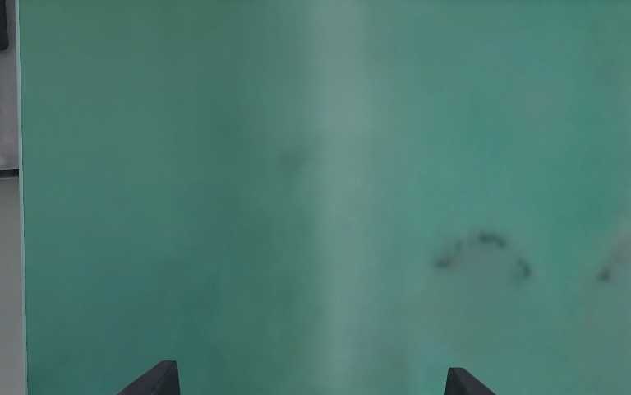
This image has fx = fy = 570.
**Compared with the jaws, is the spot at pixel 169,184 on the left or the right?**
Left.

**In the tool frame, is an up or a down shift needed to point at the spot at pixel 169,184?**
Down.

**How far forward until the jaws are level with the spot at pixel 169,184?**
6.0 inches.

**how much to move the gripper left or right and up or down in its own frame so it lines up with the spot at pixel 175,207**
2.6 inches left, 1.2 inches down.

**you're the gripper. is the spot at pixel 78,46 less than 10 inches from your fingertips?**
Yep.

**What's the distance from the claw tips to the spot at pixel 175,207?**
6.5 inches.

